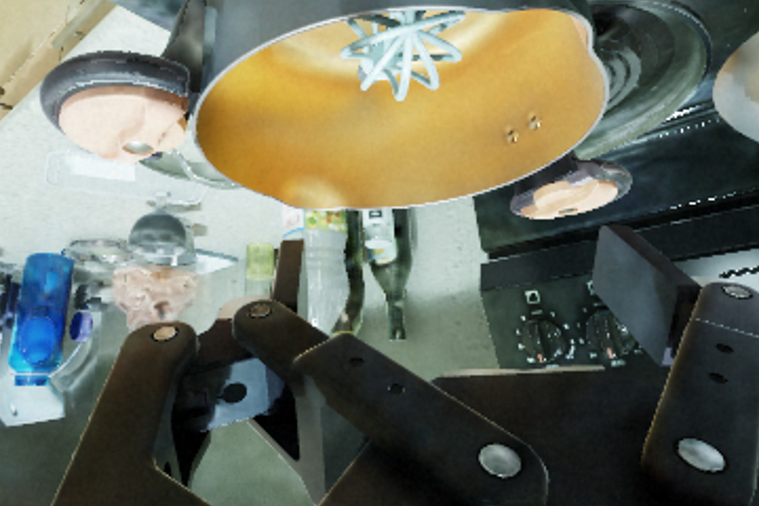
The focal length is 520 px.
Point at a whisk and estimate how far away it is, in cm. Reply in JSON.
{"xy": [378, 66], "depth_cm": 20.9}
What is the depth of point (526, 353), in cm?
64.3
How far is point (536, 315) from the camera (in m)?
0.634
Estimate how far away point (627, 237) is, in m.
0.140
